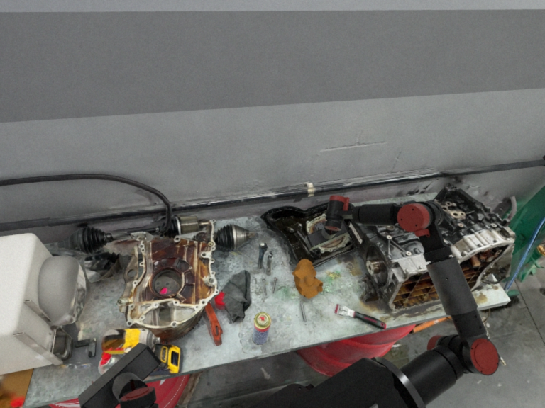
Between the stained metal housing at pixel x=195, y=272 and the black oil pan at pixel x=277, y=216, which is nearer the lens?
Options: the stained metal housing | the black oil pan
the stained metal housing
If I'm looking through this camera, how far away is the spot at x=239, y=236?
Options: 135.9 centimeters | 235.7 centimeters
135.9 centimeters
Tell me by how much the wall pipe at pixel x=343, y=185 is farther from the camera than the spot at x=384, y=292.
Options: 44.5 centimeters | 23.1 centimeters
23.1 centimeters
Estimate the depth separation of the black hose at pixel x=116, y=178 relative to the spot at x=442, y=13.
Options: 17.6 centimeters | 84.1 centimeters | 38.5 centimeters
17.6 centimeters
